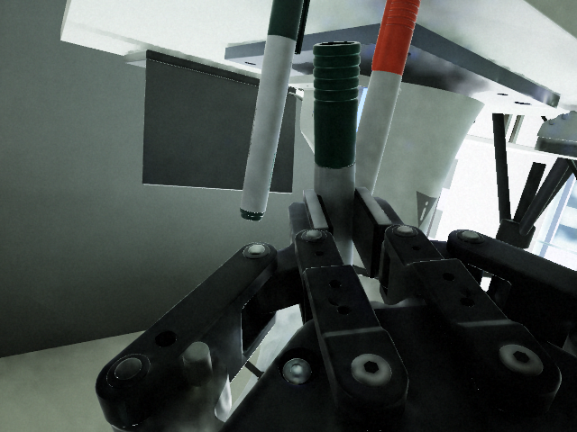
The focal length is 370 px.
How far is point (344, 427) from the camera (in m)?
0.061
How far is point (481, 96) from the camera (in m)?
0.396
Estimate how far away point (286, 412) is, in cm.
6.4
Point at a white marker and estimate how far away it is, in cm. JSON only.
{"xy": [271, 95], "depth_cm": 21.3}
